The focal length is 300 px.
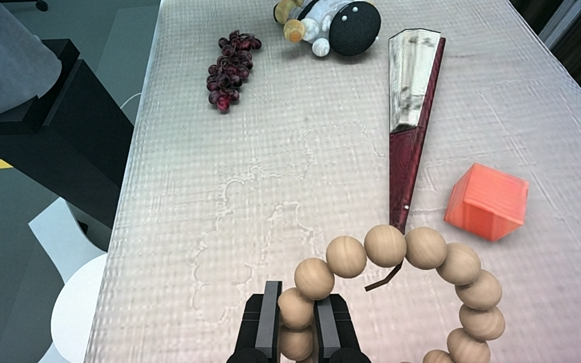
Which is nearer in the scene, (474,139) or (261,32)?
(474,139)

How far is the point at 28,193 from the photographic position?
114.5 cm

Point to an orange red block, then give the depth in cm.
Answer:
(501, 205), 27.5 cm

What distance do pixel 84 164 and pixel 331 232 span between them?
44.1 centimetres

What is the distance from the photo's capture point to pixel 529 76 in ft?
1.39

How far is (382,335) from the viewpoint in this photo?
0.27 m

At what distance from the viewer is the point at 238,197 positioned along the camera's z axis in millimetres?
345

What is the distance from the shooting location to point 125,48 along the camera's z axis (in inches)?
61.61

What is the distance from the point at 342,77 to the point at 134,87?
1308mm

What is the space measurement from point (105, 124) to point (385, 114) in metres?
0.48

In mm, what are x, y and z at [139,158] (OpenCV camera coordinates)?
(-192, -29, 378)

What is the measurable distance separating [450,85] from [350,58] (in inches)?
5.84

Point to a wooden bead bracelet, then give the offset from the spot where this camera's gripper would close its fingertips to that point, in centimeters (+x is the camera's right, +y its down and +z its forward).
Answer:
(298, 303), offset (0.0, -1.0, -1.6)

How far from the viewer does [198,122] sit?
0.40m

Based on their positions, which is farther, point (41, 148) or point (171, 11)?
point (171, 11)

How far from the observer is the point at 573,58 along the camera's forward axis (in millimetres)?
684

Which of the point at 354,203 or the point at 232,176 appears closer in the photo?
the point at 354,203

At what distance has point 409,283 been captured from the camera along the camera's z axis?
29.0 cm

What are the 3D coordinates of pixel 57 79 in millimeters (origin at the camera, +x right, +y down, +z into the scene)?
(-337, -147, 429)
